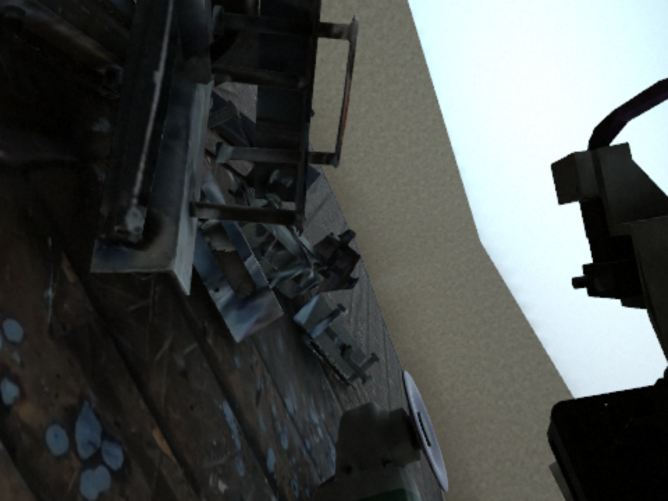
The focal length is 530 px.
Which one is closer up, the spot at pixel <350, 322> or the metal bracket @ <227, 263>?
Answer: metal bracket @ <227, 263>
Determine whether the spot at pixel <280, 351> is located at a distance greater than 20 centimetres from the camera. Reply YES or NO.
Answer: YES
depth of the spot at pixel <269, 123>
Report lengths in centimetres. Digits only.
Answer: 34.9
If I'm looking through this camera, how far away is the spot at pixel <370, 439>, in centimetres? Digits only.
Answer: 38.2
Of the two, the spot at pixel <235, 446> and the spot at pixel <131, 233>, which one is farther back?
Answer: spot at pixel <235, 446>
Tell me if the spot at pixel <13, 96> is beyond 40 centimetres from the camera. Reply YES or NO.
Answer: NO
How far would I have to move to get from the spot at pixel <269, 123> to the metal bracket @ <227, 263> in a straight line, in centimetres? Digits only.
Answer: 9.7
